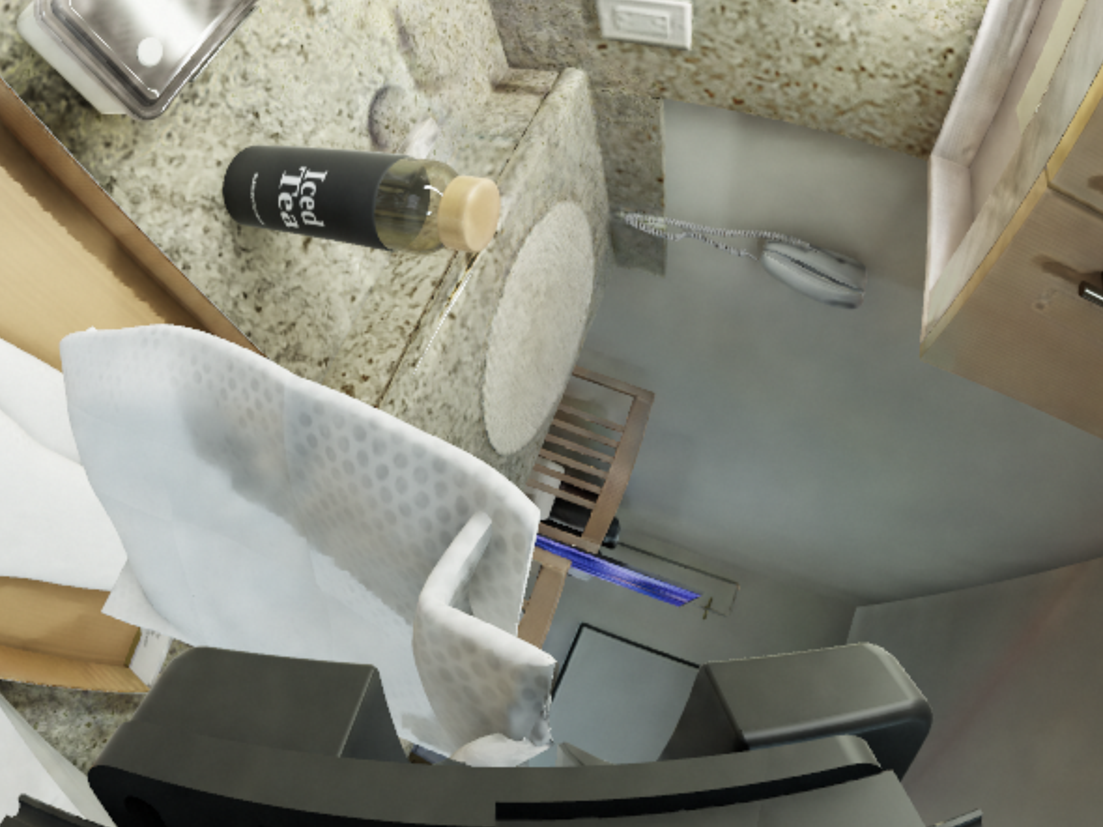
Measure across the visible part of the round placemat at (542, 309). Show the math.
Actual span ≈ 38.3 cm
Edges: (506, 456), (569, 200)
Span in the image = √((569 − 506)² + (456 − 200)²) = 264 px
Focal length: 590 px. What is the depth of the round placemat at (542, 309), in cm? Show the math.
Distance from the camera = focal length × actual span ÷ span in the image = 590 × 38.3 ÷ 264 = 85.6 cm
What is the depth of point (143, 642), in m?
0.445
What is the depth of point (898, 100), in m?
0.515
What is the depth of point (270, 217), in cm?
40.8
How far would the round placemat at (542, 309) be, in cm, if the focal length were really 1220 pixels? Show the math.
Distance from the camera = focal length × actual span ÷ span in the image = 1220 × 38.3 ÷ 264 = 177.0 cm
